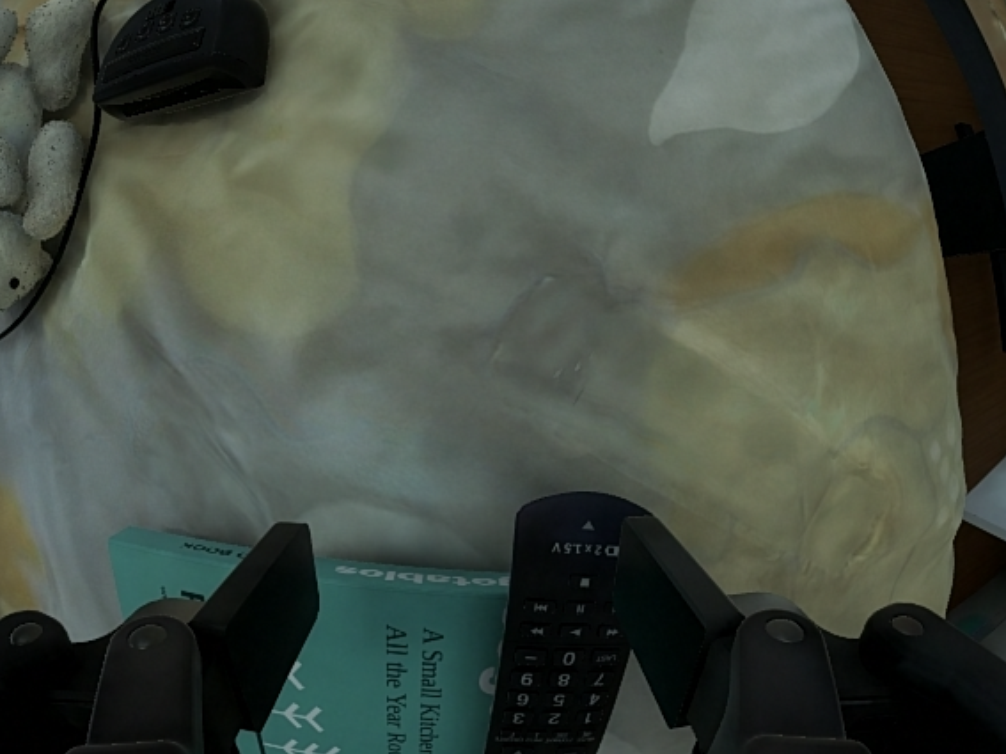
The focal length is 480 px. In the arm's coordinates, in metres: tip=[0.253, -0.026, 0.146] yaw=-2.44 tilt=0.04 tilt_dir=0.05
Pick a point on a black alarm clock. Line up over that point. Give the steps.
Black alarm clock: at (187, 73)
Going straight down, the gripper lands at: (474, 446)
Gap right in the picture ~ -0.128 m
Gap up in the picture ~ 0.170 m
Picture right, in the arm's axes = (cos(yaw), sin(yaw)) = (cos(-2.44), sin(-2.44)) = (-0.764, -0.645)
Picture up, in the arm's axes = (-sin(yaw), cos(yaw)) = (0.645, -0.764)
Move = gap right * picture right + gap up * picture up = -0.128 * (-0.764, -0.645) + 0.170 * (0.645, -0.764) = (0.207, -0.047) m
Goal = tip + move = (0.253, -0.026) + (0.207, -0.047) = (0.460, -0.073) m
Length of the move = sqrt(0.207**2 + (-0.047)**2) = 0.212 m
Already lined up (within 0.02 m)? 0.212 >= 0.02, so no
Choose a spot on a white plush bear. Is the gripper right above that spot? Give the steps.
White plush bear: at (9, 139)
Going straight down, the gripper lands at: (474, 446)
Gap right in the picture ~ -0.251 m
Gap up in the picture ~ 0.169 m
Picture right, in the arm's axes = (cos(yaw), sin(yaw)) = (cos(-2.44), sin(-2.44)) = (-0.764, -0.645)
Picture up, in the arm's axes = (-sin(yaw), cos(yaw)) = (0.645, -0.764)
Move = gap right * picture right + gap up * picture up = -0.251 * (-0.764, -0.645) + 0.169 * (0.645, -0.764) = (0.301, 0.033) m
Goal = tip + move = (0.253, -0.026) + (0.301, 0.033) = (0.554, 0.007) m
Length of the move = sqrt(0.301**2 + 0.033**2) = 0.303 m
Lined up (within 0.02 m)? 0.303 >= 0.02, so no
